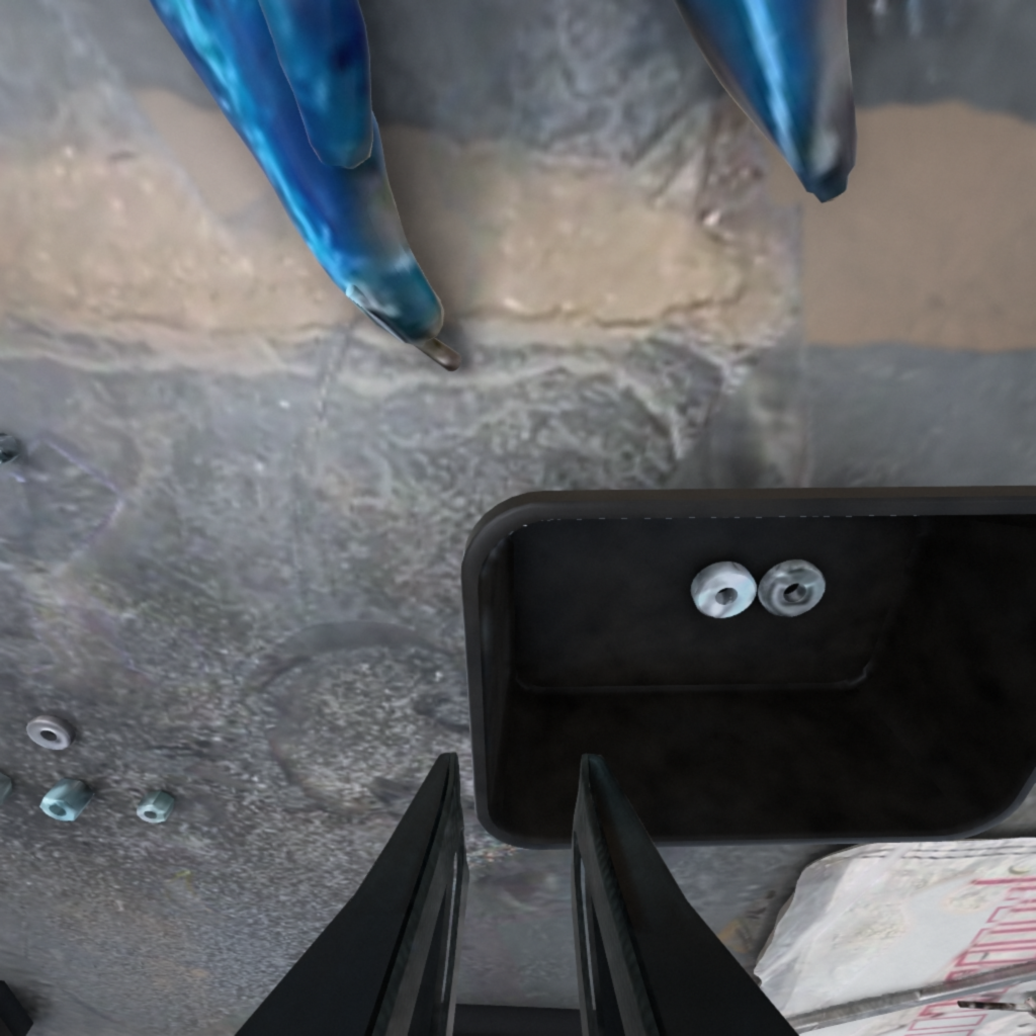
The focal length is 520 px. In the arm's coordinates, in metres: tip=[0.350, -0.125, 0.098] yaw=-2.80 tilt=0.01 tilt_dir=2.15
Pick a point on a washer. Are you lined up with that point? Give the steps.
Washer: pixel (39, 734)
Where the gripper would land: (516, 540)
Error right in the picture ~ -0.209 m
Error up in the picture ~ -0.099 m
Picture right, in the arm's axes = (cos(yaw), sin(yaw)) = (cos(-2.80), sin(-2.80)) = (-0.942, -0.335)
Picture up, in the arm's axes = (-sin(yaw), cos(yaw)) = (0.335, -0.942)
Move = error right * picture right + error up * picture up = -0.209 * (-0.942, -0.335) + (-0.099) * (0.335, -0.942) = (0.164, 0.163) m
New position = tip + move = (0.350, -0.125) + (0.164, 0.163) = (0.514, 0.038) m
Distance to move = sqrt(0.164**2 + 0.163**2) = 0.231 m
Lined up (within 0.02 m)? 0.231 >= 0.02, so no
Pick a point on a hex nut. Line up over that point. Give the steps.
Hex nut: pixel (56, 805)
Where the gripper would land: (516, 540)
Error right in the picture ~ -0.216 m
Error up in the picture ~ -0.141 m
Picture right, in the arm's axes = (cos(yaw), sin(yaw)) = (cos(-2.80), sin(-2.80)) = (-0.942, -0.335)
Picture up, in the arm's axes = (-sin(yaw), cos(yaw)) = (0.335, -0.942)
Move = error right * picture right + error up * picture up = -0.216 * (-0.942, -0.335) + (-0.141) * (0.335, -0.942) = (0.156, 0.205) m
New position = tip + move = (0.350, -0.125) + (0.156, 0.205) = (0.506, 0.080) m
Distance to move = sqrt(0.156**2 + 0.205**2) = 0.258 m
Lined up to begin with (within 0.02 m)? 0.258 >= 0.02, so no
